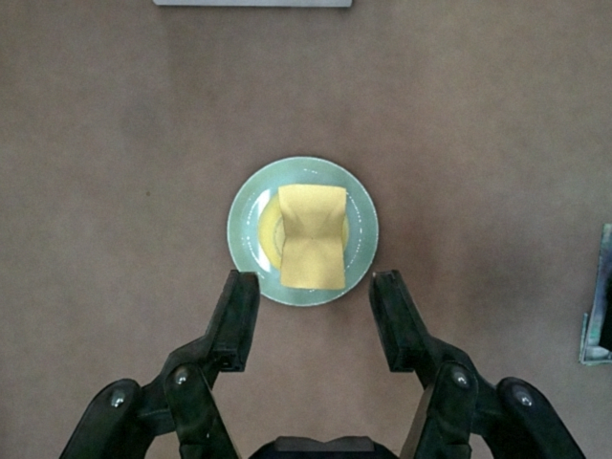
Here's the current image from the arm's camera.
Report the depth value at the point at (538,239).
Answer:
11.7 in
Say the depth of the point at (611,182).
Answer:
11.2 in
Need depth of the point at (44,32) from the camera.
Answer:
10.4 in
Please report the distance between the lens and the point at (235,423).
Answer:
13.4 in
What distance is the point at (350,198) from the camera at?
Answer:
11.2 in
